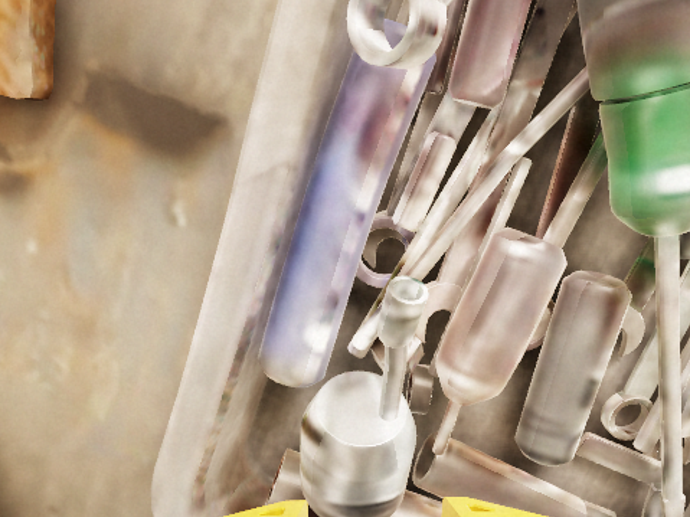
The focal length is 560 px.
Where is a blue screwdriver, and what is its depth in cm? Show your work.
Position in the image: (303, 307)
Edges: (302, 199), (371, 223)
Span in the image = sqrt((371 - 302)**2 + (223 - 199)**2) = 73 px
Physical span ~ 2.1 cm
Distance = focal length * physical span / span in the image = 560 * 2.1 / 73 = 16.1 cm
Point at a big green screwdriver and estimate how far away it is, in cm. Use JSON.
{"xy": [654, 71], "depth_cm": 13.0}
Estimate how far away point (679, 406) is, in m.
0.17
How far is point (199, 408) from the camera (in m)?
0.17
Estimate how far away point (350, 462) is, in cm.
15.8
